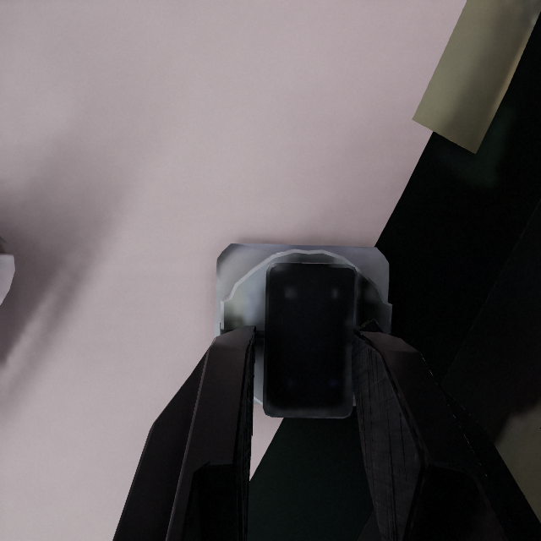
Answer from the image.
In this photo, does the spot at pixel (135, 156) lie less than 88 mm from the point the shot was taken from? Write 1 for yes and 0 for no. 0
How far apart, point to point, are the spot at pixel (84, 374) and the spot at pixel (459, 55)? Close to 150 mm.
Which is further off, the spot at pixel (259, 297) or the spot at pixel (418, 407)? It would be the spot at pixel (259, 297).
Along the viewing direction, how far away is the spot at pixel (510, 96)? It's 128 mm away.
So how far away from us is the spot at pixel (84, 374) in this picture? About 128 mm.
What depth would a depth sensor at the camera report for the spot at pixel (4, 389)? It's roughly 127 mm from the lens.
